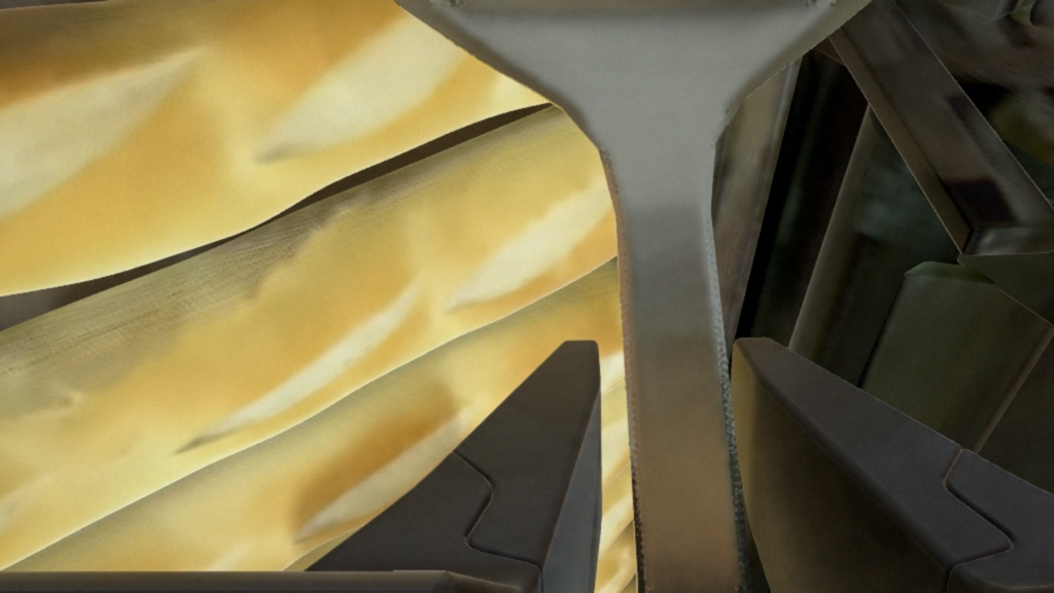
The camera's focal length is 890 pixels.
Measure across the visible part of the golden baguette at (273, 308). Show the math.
Real span ≈ 6.5 cm
Opposite edges: (238, 237), (323, 409)
Apparent span = √((323 - 238)² + (409 - 237)²) = 192 px
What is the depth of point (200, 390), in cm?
27.1
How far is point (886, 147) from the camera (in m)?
0.34
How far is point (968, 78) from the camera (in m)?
0.34
